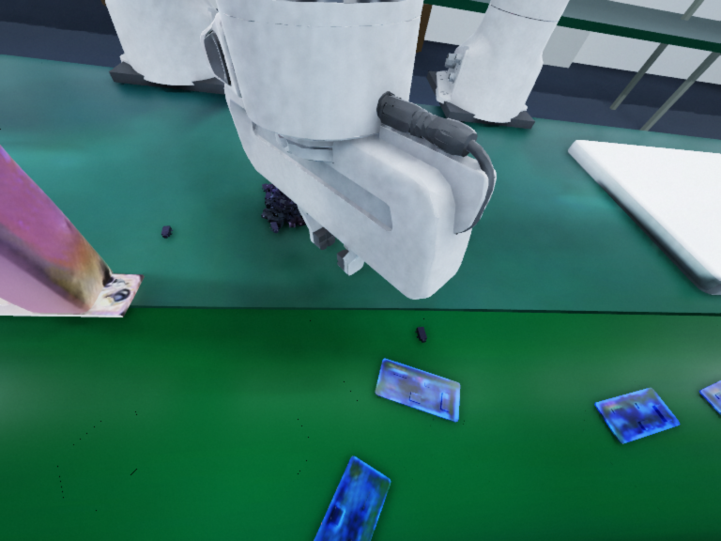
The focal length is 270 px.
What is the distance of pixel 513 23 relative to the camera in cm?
41.2

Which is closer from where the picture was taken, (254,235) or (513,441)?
(513,441)

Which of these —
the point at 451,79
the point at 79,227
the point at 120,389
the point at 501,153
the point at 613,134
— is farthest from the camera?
the point at 613,134

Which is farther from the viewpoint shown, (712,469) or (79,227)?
(79,227)

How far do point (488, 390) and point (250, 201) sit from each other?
30.5 cm

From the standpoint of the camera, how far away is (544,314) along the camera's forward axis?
0.27 m

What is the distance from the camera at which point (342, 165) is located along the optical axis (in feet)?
0.46

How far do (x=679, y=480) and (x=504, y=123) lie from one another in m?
0.54

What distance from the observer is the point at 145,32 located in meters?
0.39

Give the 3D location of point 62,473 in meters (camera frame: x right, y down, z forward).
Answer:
(-0.176, 0.120, 0.161)

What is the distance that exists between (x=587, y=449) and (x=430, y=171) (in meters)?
0.24

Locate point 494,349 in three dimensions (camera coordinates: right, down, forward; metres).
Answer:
(0.120, 0.071, 0.244)

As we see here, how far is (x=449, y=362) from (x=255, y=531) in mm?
171

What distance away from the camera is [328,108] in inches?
4.48

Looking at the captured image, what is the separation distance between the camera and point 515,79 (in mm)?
461

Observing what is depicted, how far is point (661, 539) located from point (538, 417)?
0.09 metres

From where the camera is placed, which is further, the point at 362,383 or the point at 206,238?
the point at 206,238

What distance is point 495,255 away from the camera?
310 millimetres

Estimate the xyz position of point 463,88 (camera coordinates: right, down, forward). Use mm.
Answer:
(187, -330, 495)

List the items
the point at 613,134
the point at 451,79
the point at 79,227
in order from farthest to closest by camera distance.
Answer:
the point at 613,134
the point at 451,79
the point at 79,227

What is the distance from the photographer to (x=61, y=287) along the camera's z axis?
18.8 cm

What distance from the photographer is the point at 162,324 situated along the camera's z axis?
0.22 meters

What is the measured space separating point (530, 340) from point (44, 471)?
361 mm
